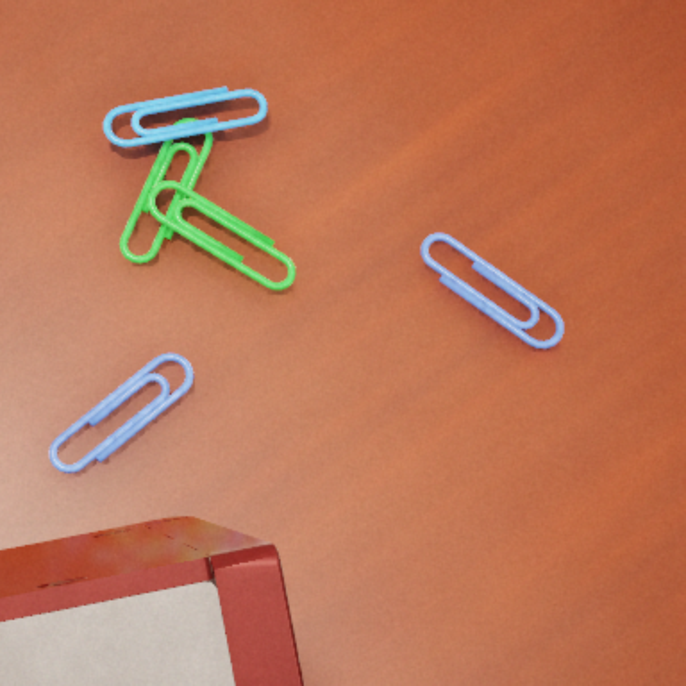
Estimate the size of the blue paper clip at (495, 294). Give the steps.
Real size ≈ 2.8 cm
Edge pixels: (422, 242), (560, 340)
Size in the image = √((560 - 422)² + (340 - 242)²) = 169 px
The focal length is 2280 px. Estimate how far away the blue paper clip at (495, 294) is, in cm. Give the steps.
Depth = focal length · real size / size in the image = 2280 · 2.8 / 169 = 37.8 cm
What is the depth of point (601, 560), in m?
0.369
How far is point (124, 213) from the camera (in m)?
0.382
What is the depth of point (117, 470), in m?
0.368
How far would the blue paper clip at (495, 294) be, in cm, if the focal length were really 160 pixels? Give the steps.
Depth = focal length · real size / size in the image = 160 · 2.8 / 169 = 2.7 cm
